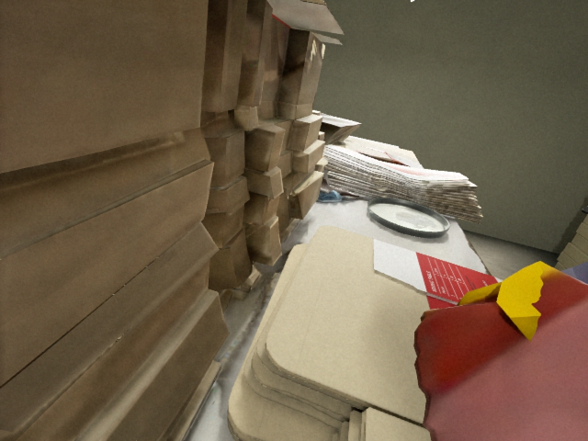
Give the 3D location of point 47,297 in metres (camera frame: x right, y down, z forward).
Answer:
(-0.069, 0.022, 0.088)

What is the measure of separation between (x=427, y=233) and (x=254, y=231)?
1.122 feet

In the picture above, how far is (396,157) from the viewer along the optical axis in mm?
1042

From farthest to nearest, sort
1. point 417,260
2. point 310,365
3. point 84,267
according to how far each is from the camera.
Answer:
1. point 417,260
2. point 310,365
3. point 84,267

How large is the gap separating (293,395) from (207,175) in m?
0.141

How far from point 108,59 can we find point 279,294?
0.237 m

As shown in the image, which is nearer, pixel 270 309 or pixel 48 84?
pixel 48 84

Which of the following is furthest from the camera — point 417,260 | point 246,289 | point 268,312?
point 417,260

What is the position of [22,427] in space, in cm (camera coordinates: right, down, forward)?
(-7.5, 5.7, 8.6)

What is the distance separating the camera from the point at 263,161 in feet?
0.830

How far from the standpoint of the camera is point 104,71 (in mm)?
85

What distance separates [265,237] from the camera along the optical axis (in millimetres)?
278

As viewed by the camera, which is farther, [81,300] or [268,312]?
[268,312]

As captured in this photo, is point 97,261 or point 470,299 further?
point 97,261

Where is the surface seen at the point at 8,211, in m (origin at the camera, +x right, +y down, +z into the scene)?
(-0.070, -0.002, 0.076)

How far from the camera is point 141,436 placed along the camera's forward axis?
133mm

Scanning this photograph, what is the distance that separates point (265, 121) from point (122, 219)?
0.207 meters

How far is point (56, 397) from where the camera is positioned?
9.4 cm

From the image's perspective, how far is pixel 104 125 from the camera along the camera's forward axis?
9.0 cm

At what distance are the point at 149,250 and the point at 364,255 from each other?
251mm

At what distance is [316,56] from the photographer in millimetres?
371

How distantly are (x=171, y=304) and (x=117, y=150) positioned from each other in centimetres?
7.4

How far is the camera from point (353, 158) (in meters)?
0.710
